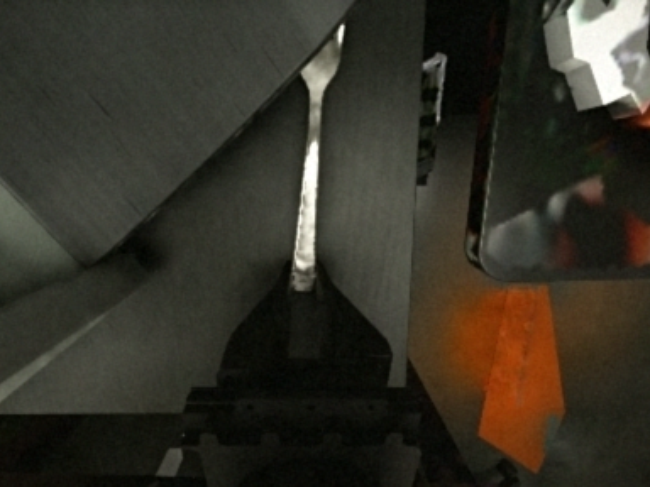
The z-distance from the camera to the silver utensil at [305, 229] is 17 centimetres.
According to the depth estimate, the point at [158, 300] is 18 centimetres from the camera.
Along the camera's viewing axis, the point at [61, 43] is 10 centimetres out.
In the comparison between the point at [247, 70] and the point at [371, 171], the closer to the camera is the point at [247, 70].
